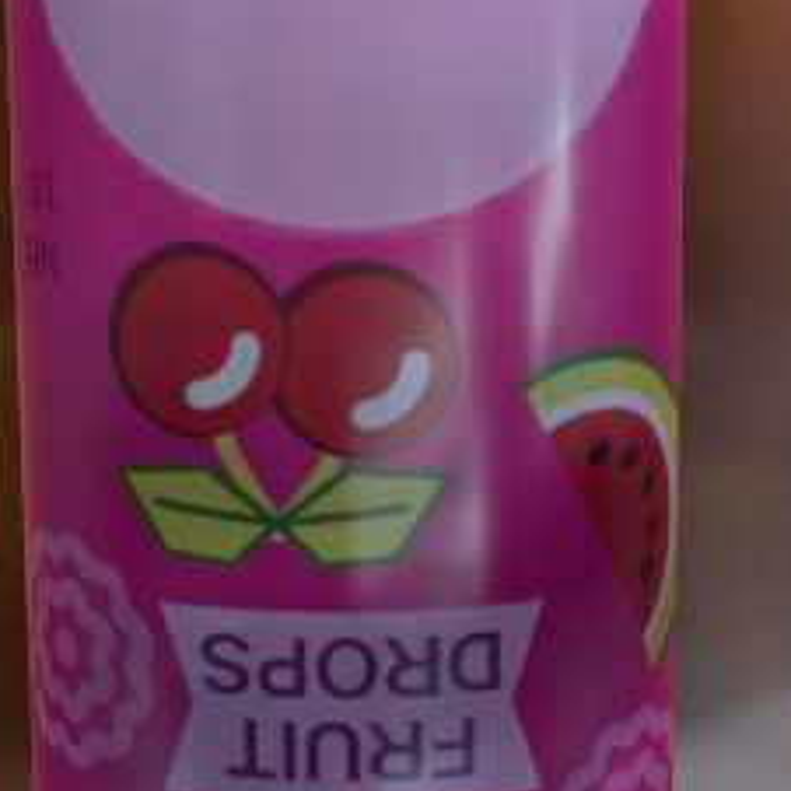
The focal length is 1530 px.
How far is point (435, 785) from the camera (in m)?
0.085
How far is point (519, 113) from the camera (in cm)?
8.1
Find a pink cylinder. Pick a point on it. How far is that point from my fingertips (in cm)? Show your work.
Where the fingertips would meet: at (372, 536), depth ≈ 8.4 cm
Pink cylinder: at (446, 281), depth ≈ 8.2 cm
Forward = object depth − fingertip depth = 8.2 − 8.4 = -0.2 cm
Right of the fingertips ≈ 0.4 cm
Down from the fingertips ≈ -1.4 cm
Straight-line distance = √(forward² + right² + down²) = √((-0.2)² + 0.4² + (-1.4)²) = 1.5 cm
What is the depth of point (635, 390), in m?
0.087
